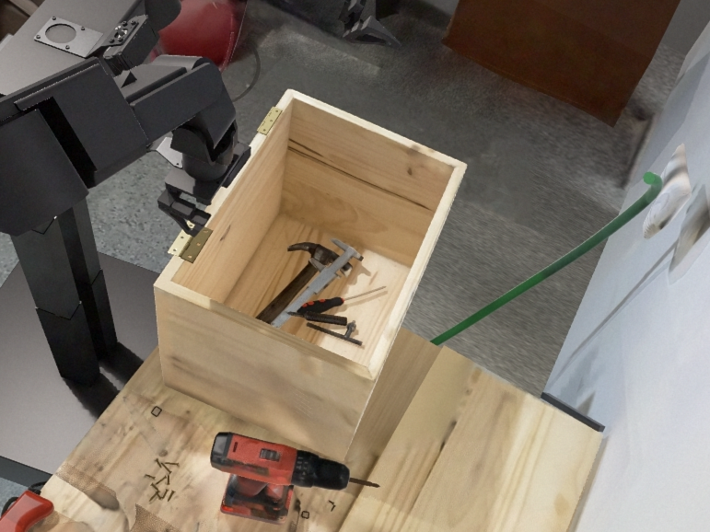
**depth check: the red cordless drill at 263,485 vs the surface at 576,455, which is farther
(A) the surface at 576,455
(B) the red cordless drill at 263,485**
(A)

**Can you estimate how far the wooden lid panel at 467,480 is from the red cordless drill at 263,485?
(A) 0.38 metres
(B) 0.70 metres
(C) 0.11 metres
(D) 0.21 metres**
(A)

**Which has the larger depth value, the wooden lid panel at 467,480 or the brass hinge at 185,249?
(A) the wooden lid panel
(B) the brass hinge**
(A)

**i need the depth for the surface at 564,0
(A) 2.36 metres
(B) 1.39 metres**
(A)

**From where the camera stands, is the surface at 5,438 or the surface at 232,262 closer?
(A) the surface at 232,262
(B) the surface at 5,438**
(A)

